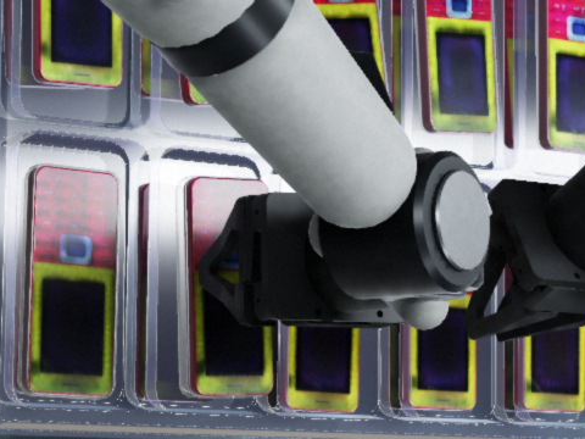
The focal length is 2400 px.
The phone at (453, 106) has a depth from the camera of 1.45 m.
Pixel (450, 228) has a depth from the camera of 1.06 m.
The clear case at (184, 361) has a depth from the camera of 1.33 m.
